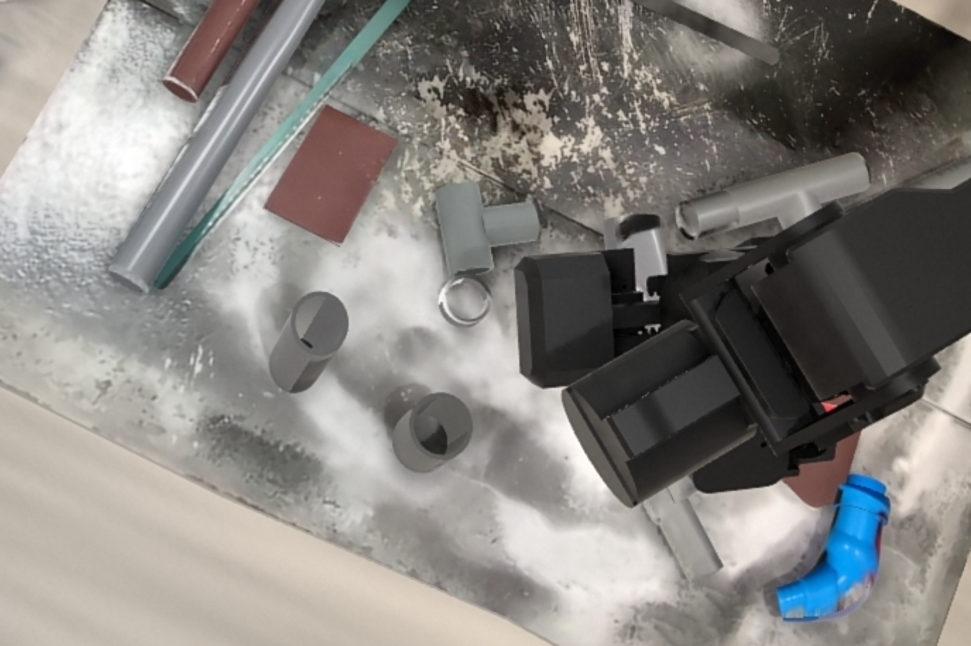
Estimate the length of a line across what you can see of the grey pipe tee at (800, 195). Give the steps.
Physical size ≈ 11.4 cm
Edge pixels: (680, 230), (870, 175)
Size in the image = √((870 - 680)² + (230 - 175)²) = 198 px
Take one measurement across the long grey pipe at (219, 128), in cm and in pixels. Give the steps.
Physical size ≈ 2.5 cm
Edge pixels: (200, 117), (239, 140)
Size in the image = √((239 - 200)² + (140 - 117)²) = 45 px
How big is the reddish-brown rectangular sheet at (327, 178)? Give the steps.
Physical size ≈ 7.0 cm
Edge pixels: (301, 226), (359, 121)
Size in the image = √((359 - 301)² + (226 - 121)²) = 120 px
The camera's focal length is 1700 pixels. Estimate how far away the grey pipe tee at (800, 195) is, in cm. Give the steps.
Depth = focal length · physical size / size in the image = 1700 · 11.4 / 198 = 97.9 cm
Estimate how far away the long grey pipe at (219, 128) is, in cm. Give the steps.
Depth = focal length · physical size / size in the image = 1700 · 2.5 / 45 = 94.4 cm
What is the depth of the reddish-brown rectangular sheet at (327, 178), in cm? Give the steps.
Depth = focal length · physical size / size in the image = 1700 · 7.0 / 120 = 99.2 cm
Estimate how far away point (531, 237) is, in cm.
94.2
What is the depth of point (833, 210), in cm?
65.0
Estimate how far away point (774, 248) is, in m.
0.653
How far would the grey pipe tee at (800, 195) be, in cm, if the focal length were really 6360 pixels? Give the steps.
Depth = focal length · physical size / size in the image = 6360 · 11.4 / 198 = 366.2 cm
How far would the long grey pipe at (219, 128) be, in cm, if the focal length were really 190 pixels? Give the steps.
Depth = focal length · physical size / size in the image = 190 · 2.5 / 45 = 10.6 cm
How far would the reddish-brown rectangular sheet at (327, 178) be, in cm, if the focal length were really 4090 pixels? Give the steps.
Depth = focal length · physical size / size in the image = 4090 · 7.0 / 120 = 238.6 cm
